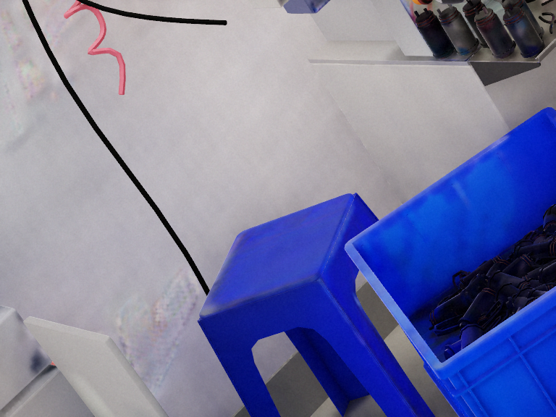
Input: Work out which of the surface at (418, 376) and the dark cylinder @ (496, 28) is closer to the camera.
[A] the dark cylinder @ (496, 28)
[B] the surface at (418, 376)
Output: [A] the dark cylinder @ (496, 28)
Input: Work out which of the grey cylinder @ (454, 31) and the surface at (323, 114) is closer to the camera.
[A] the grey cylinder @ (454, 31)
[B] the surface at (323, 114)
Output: [A] the grey cylinder @ (454, 31)
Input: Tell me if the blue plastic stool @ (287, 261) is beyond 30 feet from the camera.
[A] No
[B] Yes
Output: [A] No
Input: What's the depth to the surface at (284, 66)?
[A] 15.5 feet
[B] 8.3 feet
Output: [A] 15.5 feet
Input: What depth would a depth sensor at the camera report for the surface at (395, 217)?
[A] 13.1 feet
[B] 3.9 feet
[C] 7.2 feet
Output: [A] 13.1 feet
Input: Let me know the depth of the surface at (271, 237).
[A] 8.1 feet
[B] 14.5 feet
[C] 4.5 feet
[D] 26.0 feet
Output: [B] 14.5 feet
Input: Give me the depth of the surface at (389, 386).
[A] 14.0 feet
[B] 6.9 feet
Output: [A] 14.0 feet
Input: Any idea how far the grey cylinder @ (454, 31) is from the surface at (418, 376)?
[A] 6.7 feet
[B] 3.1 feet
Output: [B] 3.1 feet
